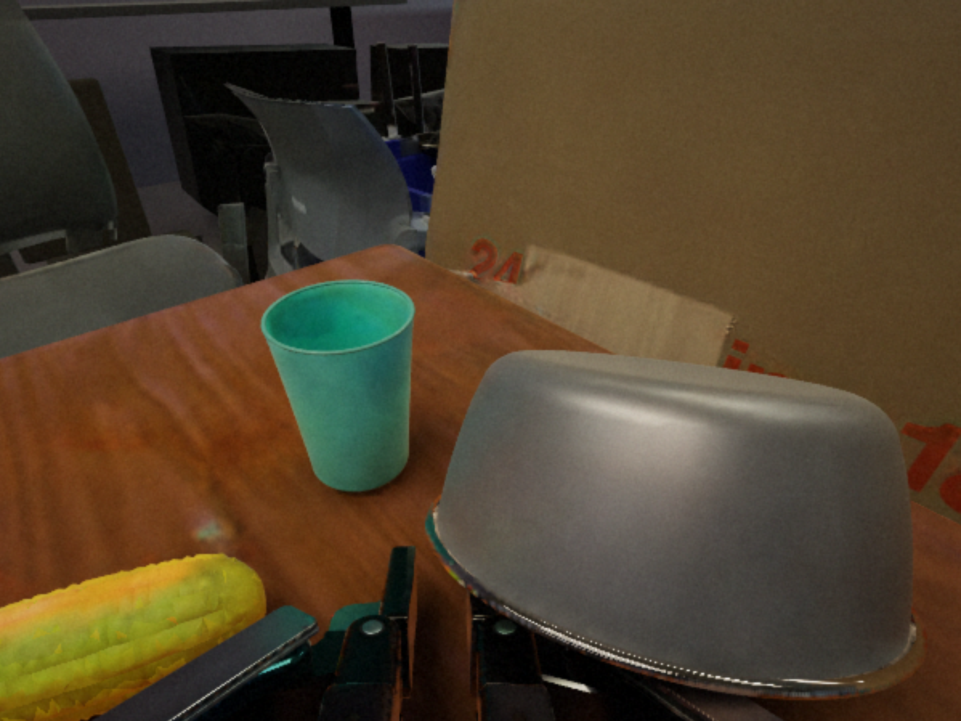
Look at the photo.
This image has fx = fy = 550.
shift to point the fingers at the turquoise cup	3.6cm to the left; 5.7cm up
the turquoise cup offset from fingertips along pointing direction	1.5cm
